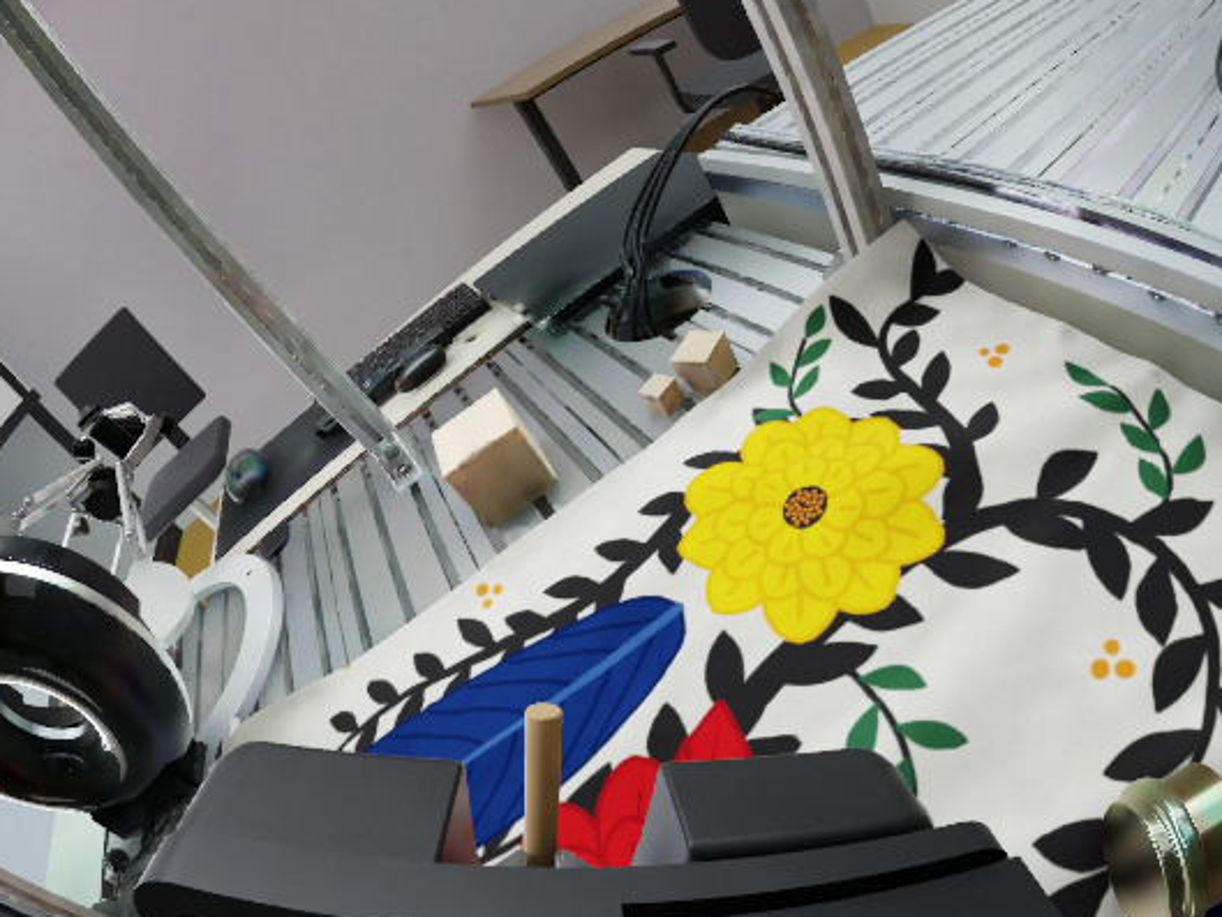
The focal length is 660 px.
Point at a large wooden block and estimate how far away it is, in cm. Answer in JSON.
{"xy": [465, 453], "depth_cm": 43.0}
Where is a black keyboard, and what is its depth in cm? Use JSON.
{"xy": [458, 317], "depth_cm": 71.3}
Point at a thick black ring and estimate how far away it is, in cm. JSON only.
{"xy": [112, 721], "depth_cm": 34.5}
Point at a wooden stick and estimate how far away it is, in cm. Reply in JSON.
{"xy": [541, 724], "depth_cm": 12.7}
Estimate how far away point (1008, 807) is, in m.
0.186
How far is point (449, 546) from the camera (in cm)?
47.2
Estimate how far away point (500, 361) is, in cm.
62.9
